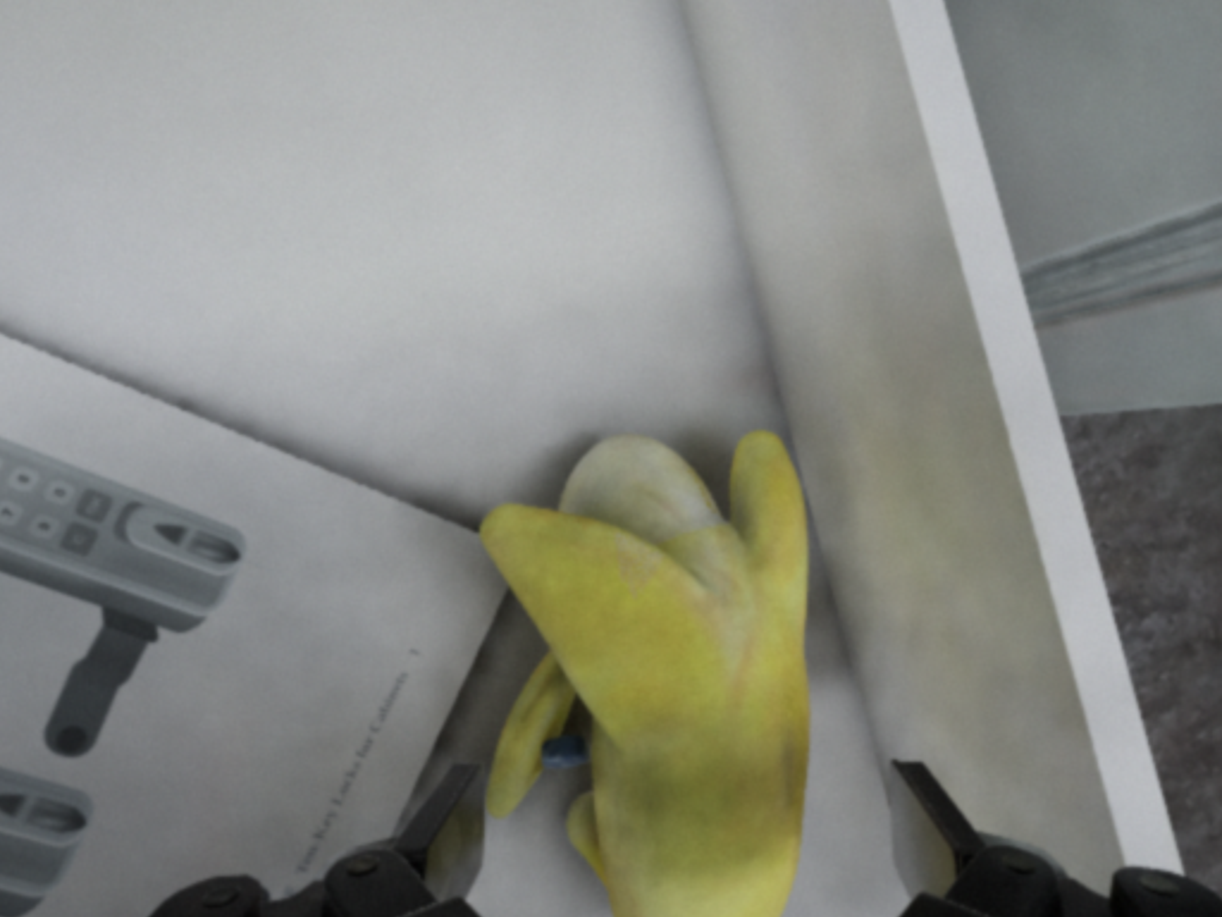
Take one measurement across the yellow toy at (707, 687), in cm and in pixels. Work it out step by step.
True size: about 6.7 cm
Endpoints: (522, 691), (809, 685)
Size in pixels = sqrt((809 - 522)^2 + (691 - 685)^2) = 287 px
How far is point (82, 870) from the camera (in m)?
0.16
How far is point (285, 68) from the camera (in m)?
0.20
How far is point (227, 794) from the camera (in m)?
0.17
